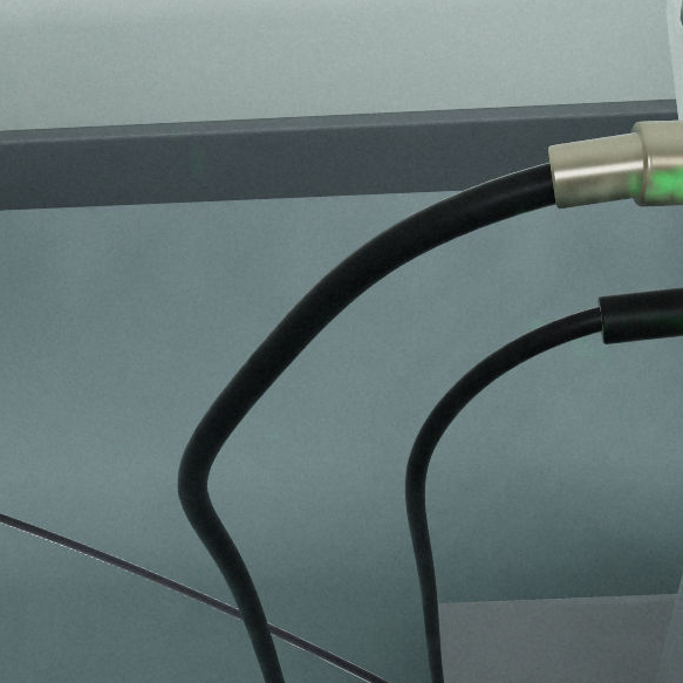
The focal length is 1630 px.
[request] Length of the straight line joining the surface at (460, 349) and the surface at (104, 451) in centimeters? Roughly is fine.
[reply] 25 cm
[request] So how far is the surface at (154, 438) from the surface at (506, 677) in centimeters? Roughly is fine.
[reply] 29 cm
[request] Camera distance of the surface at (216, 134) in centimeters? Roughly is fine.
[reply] 111 cm
